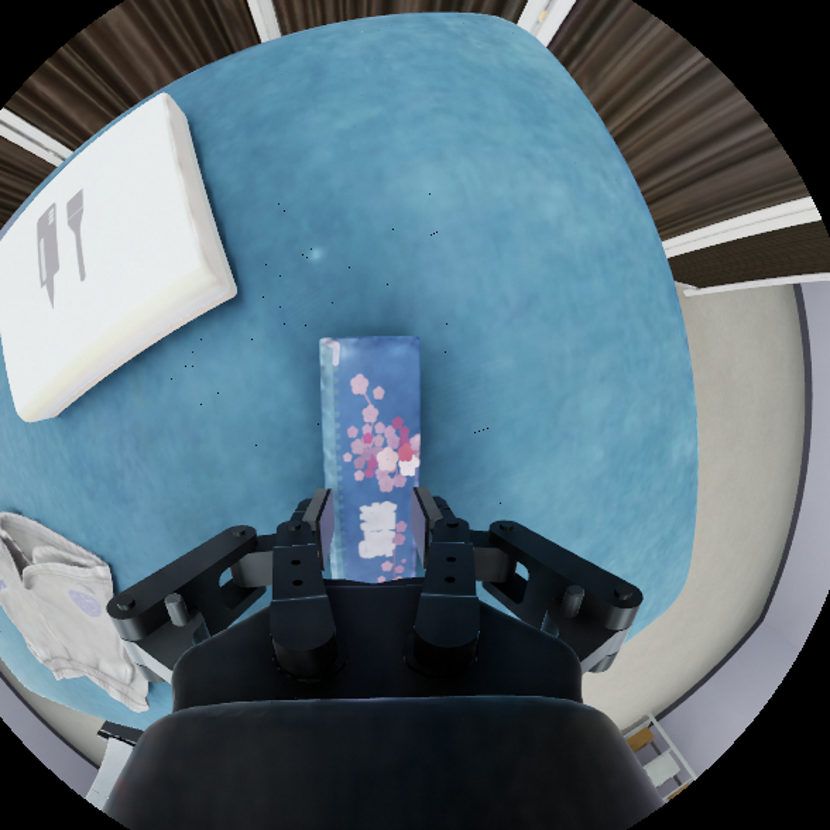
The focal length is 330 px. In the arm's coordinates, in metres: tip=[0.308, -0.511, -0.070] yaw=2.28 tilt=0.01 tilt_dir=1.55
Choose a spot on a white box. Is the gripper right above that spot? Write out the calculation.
White box: pixel (71, 271)
Spot straight below the gripper: (371, 493)
Gap right in the image: about -0.188 m
Gap up in the image: about 0.137 m
Image right, in the arm's axes = (cos(yaw), sin(yaw)) = (cos(2.28), sin(2.28)) = (-0.651, 0.759)
Image up, in the arm's axes = (-sin(yaw), cos(yaw)) = (-0.759, -0.651)
Move = gap right * image right + gap up * image up = -0.188 * (-0.651, 0.759) + 0.137 * (-0.759, -0.651) = (0.018, -0.232) m
Target = tip + move = (0.308, -0.511) + (0.018, -0.232) = (0.326, -0.743) m
Distance to move = sqrt(0.018^2 + (-0.232)^2) = 0.233 m
Lined up (within 0.02 m)? 0.233 >= 0.02, so no
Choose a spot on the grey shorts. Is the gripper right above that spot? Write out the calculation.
Grey shorts: pixel (71, 586)
Spot straight below the gripper: (371, 493)
Gap right in the image: about -0.310 m
Gap up in the image: about -0.134 m
Image right, in the arm's axes = (cos(yaw), sin(yaw)) = (cos(2.28), sin(2.28)) = (-0.651, 0.759)
Image up, in the arm's axes = (-sin(yaw), cos(yaw)) = (-0.759, -0.651)
Move = gap right * image right + gap up * image up = -0.310 * (-0.651, 0.759) + (-0.134) * (-0.759, -0.651) = (0.304, -0.148) m
Target = tip + move = (0.308, -0.511) + (0.304, -0.148) = (0.612, -0.659) m
Distance to move = sqrt(0.304^2 + (-0.148)^2) = 0.338 m
Lined up (within 0.02 m)? 0.338 >= 0.02, so no
